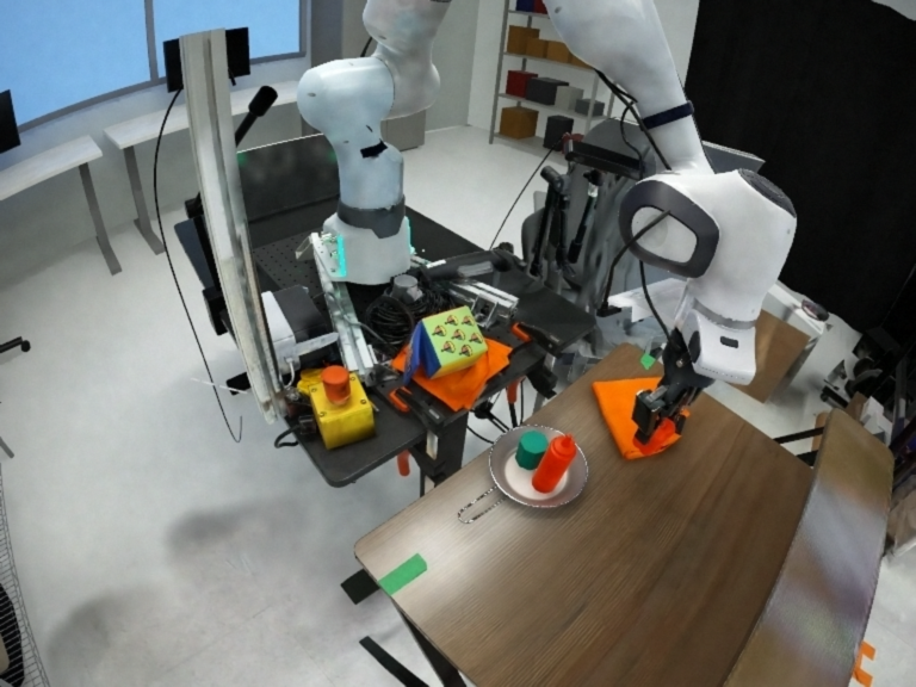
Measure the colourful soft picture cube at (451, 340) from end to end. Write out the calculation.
True size ≈ 11.4 cm
Edge pixels: (405, 356), (479, 331)
Size in pixels = √((479 - 405)² + (356 - 331)²) = 78 px
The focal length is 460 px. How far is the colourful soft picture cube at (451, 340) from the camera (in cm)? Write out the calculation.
Distance = focal length × true size / size in pixels = 460 × 11.4 / 78 = 67.2 cm
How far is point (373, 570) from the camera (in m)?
0.480
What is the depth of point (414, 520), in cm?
53.7
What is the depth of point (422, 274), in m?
0.812
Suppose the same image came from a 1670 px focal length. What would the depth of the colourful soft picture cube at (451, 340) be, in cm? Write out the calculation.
Distance = focal length × true size / size in pixels = 1670 × 11.4 / 78 = 244.1 cm
